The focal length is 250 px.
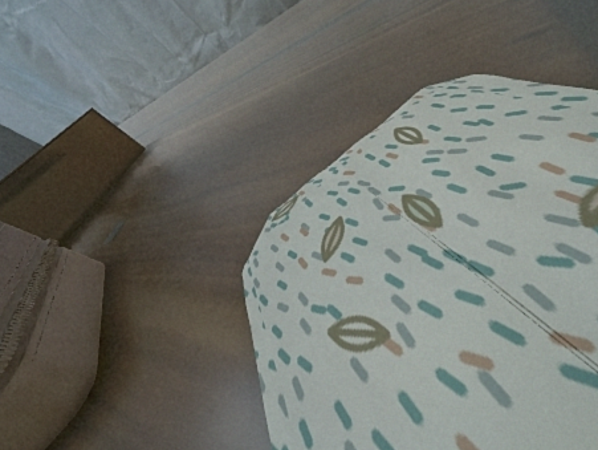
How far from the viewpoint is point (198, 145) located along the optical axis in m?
0.221

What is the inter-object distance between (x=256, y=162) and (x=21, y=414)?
0.380ft

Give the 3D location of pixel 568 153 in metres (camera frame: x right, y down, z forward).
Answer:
(0.048, -0.013, 0.038)

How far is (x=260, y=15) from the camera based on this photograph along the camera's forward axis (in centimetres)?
45.4

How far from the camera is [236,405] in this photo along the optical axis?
69mm

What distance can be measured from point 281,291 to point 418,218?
0.036 m

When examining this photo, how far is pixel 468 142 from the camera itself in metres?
0.051

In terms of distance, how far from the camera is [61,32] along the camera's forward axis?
0.639 metres

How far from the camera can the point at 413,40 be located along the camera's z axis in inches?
4.49

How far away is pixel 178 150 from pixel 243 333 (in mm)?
219

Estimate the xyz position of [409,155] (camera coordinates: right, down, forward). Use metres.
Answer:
(0.029, -0.018, 0.060)

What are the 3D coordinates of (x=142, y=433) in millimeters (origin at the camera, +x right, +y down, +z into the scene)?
(-41, 55, 83)

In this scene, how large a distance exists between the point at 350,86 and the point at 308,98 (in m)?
0.031

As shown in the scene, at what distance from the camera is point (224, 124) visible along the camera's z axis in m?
0.214

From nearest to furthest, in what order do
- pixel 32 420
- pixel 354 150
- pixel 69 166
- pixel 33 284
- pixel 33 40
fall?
pixel 354 150 < pixel 32 420 < pixel 33 284 < pixel 69 166 < pixel 33 40

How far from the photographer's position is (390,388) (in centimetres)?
3.9

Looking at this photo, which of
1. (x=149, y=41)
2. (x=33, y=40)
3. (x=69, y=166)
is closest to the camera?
(x=69, y=166)

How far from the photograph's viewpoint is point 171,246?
0.139 meters

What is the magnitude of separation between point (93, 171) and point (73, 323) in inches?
9.41

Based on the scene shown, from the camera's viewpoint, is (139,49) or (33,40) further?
(33,40)

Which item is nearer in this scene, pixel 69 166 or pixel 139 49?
pixel 69 166

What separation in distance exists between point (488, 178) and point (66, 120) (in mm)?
1345
